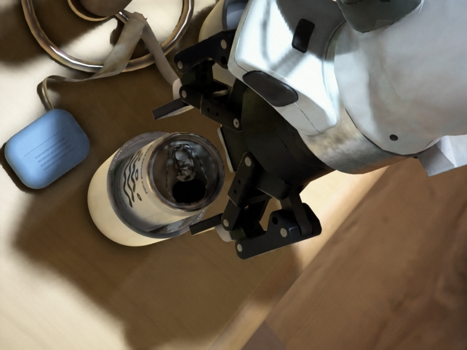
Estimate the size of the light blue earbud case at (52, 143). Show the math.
Real size: about 5.9 cm
Opposite edges: (14, 171), (79, 125)
Apparent size = sqrt((79 - 14)^2 + (171 - 125)^2) = 80 px
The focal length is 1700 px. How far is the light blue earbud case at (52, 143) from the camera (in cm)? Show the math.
Depth = focal length * real size / apparent size = 1700 * 5.9 / 80 = 125.4 cm
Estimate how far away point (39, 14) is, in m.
1.290
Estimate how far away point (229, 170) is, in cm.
131.6
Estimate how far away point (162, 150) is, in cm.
114.4
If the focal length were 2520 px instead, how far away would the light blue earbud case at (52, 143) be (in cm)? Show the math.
Depth = focal length * real size / apparent size = 2520 * 5.9 / 80 = 185.8 cm
